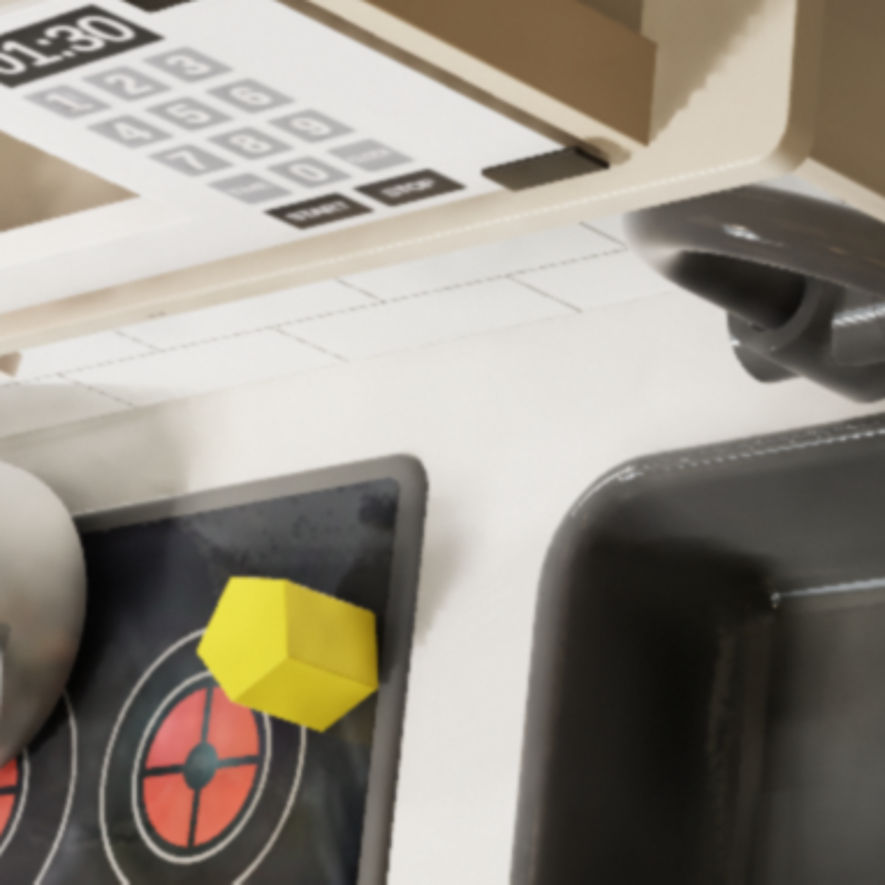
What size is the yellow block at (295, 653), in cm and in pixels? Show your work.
Physical span ≈ 5.4 cm
Opposite edges: (210, 622), (377, 684)
Span in pixels = √((377 − 210)² + (684 − 622)²) = 178 px
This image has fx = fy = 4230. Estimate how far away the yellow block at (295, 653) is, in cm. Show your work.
Depth = focal length × physical span ÷ span in pixels = 4230 × 5.4 ÷ 178 = 128.3 cm
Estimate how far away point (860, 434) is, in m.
1.186
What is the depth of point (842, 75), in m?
0.970
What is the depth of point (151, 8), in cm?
84.3
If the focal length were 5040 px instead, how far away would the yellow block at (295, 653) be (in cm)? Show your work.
Depth = focal length × physical span ÷ span in pixels = 5040 × 5.4 ÷ 178 = 152.9 cm
